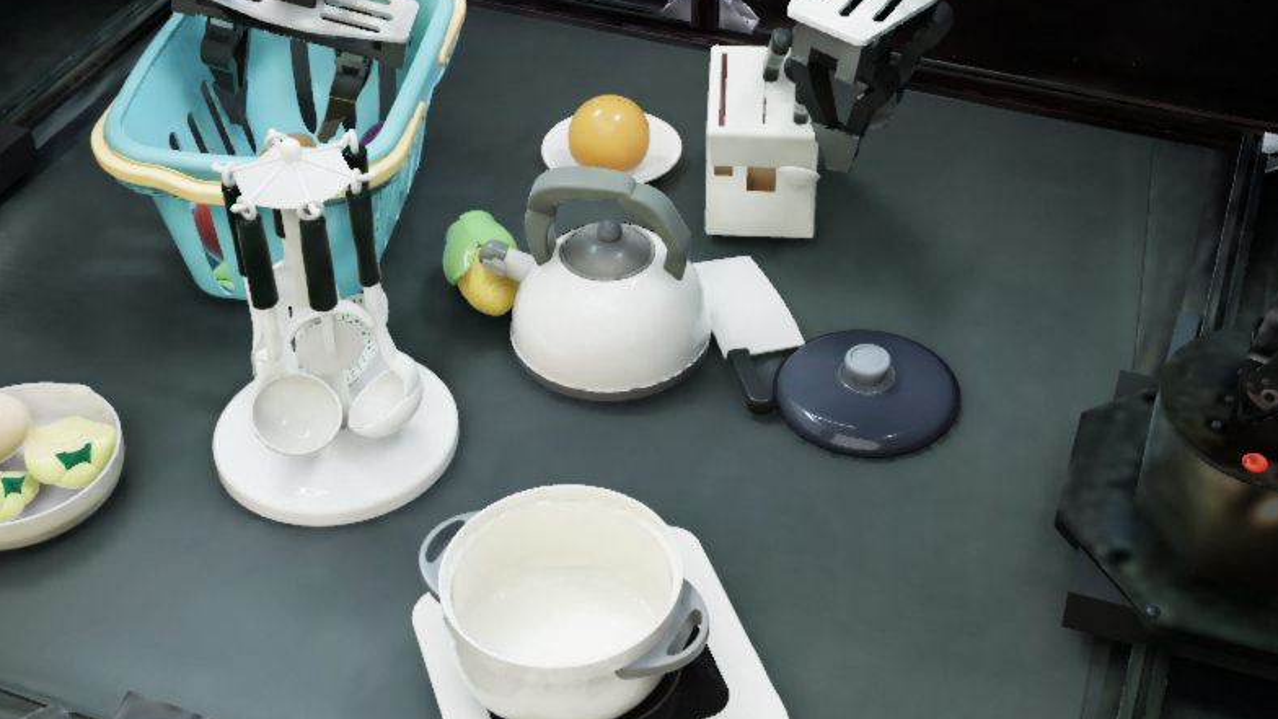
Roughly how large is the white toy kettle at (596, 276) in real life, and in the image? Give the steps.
Actual size ≈ 15.0 cm
Edge pixels: (554, 168), (643, 397)
Size in the image = sqrt((643 - 554)^2 + (397 - 168)^2) = 246 px
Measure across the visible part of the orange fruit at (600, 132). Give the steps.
Actual size ≈ 5.8 cm
Edge pixels: (568, 127), (650, 141)
Size in the image = sqrt((650 - 568)^2 + (141 - 127)^2) = 83 px
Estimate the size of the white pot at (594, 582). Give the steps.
Actual size ≈ 11.6 cm
Edge pixels: (453, 650), (683, 558)
Size in the image = sqrt((683 - 453)^2 + (650 - 558)^2) = 248 px
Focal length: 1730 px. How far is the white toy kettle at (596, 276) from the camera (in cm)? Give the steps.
Distance from the camera = focal length * actual size / size in the image = 1730 * 15.0 / 246 = 105.5 cm
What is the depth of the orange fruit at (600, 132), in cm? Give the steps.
Distance from the camera = focal length * actual size / size in the image = 1730 * 5.8 / 83 = 120.9 cm
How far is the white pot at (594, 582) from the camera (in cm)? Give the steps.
Distance from the camera = focal length * actual size / size in the image = 1730 * 11.6 / 248 = 80.9 cm
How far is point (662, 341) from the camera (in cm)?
104.8
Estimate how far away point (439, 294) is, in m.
1.135
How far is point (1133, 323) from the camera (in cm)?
113.5
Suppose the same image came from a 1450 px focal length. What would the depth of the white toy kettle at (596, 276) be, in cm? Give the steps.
Distance from the camera = focal length * actual size / size in the image = 1450 * 15.0 / 246 = 88.4 cm
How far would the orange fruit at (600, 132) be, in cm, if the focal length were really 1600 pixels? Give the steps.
Distance from the camera = focal length * actual size / size in the image = 1600 * 5.8 / 83 = 111.8 cm
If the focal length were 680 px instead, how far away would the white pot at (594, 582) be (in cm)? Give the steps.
Distance from the camera = focal length * actual size / size in the image = 680 * 11.6 / 248 = 31.8 cm
